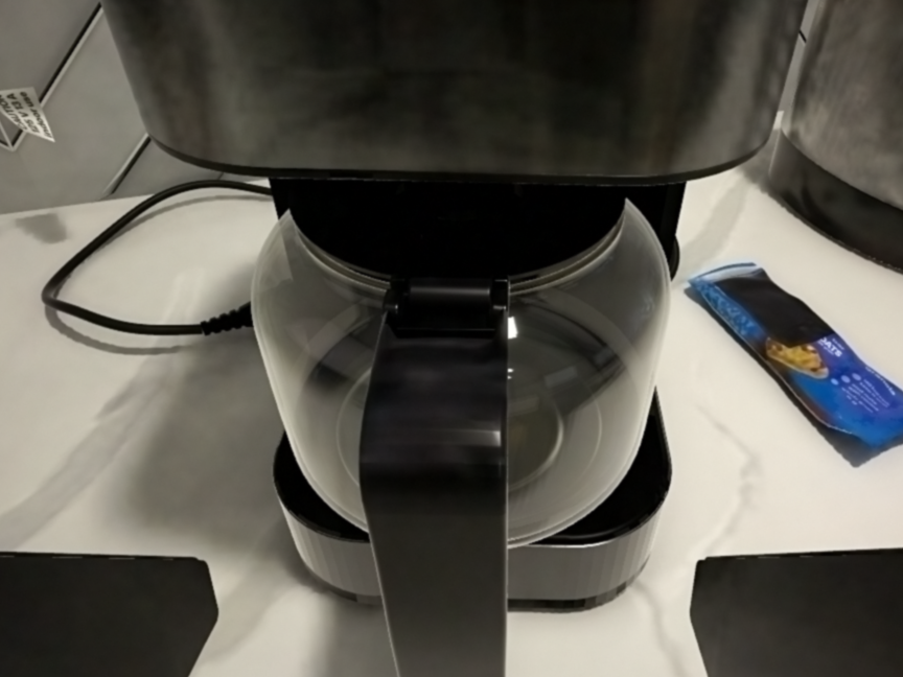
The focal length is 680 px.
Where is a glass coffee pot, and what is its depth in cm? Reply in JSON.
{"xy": [410, 399], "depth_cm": 12.0}
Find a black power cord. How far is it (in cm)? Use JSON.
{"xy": [214, 324], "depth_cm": 33.8}
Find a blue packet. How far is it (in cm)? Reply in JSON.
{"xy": [785, 342], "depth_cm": 34.0}
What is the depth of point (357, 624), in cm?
24.1
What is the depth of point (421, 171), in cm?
12.9
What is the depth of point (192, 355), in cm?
34.5
